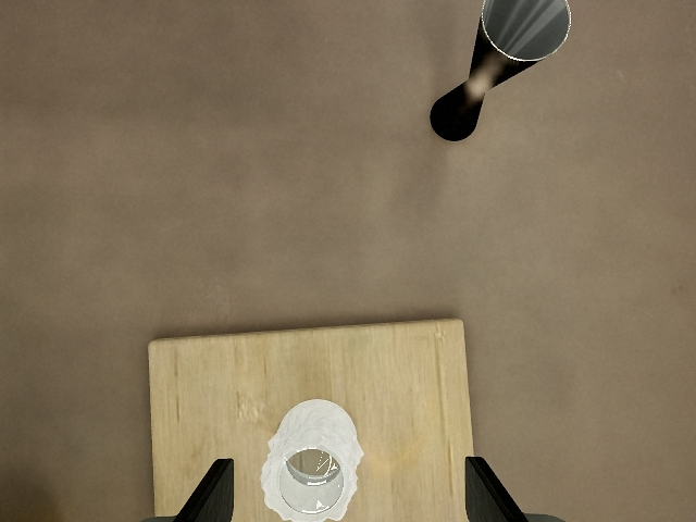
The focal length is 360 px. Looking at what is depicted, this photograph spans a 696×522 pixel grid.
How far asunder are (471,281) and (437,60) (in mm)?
186

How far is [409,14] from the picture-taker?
29.9 cm

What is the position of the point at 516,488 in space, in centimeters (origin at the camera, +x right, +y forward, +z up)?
(13.3, 28.4, -18.1)

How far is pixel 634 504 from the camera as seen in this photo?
11.25 inches

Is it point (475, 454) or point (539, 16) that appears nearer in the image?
point (539, 16)

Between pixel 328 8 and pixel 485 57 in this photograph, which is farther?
pixel 328 8

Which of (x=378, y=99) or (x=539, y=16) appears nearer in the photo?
(x=539, y=16)

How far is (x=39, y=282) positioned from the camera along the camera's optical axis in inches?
11.06

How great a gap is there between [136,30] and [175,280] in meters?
0.207

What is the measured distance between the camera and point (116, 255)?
11.16 inches

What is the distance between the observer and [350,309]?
0.287 meters

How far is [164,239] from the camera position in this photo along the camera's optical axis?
28.5cm

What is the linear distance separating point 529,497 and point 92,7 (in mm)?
530

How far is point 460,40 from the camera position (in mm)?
299

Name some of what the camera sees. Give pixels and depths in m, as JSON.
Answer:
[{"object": "metal jigger", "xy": [531, 24], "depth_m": 0.202}, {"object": "clear glass", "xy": [299, 461], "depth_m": 0.213}]

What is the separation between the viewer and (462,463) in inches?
10.59

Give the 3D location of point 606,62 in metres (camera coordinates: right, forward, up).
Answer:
(0.218, 0.302, 0.168)

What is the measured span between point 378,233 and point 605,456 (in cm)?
25.5
